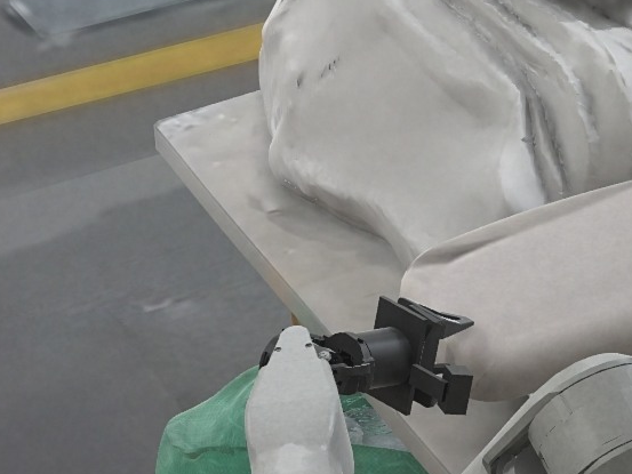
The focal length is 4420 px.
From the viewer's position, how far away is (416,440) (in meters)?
4.632

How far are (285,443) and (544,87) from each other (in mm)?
745

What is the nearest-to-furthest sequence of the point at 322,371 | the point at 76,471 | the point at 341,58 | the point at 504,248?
the point at 322,371, the point at 504,248, the point at 341,58, the point at 76,471

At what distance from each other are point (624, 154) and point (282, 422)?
688mm

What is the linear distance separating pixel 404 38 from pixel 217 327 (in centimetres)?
147.7

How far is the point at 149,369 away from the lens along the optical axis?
20.203 feet

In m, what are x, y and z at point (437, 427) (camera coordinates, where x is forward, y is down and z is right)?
(4.643, 0.200, 0.127)

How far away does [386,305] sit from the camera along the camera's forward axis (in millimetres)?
4360

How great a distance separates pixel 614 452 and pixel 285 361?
0.658 metres

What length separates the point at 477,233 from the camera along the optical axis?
4.554 meters

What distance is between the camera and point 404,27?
15.816 feet

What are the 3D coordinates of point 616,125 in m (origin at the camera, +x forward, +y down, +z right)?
(4.666, -0.118, 0.317)

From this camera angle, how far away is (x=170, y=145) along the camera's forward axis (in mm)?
5191

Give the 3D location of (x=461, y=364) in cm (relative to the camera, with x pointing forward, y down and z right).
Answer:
(442.1, 12.8, 14.5)

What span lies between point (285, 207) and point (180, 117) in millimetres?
257

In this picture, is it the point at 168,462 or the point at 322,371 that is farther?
the point at 168,462

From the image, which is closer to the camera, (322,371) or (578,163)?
(322,371)

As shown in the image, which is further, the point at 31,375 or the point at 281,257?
the point at 31,375

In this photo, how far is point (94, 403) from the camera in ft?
19.992

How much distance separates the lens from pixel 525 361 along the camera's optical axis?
4411 mm

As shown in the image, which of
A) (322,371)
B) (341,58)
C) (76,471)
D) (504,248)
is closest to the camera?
(322,371)

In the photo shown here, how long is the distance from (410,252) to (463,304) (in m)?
0.357

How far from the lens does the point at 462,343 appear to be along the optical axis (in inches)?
174.25
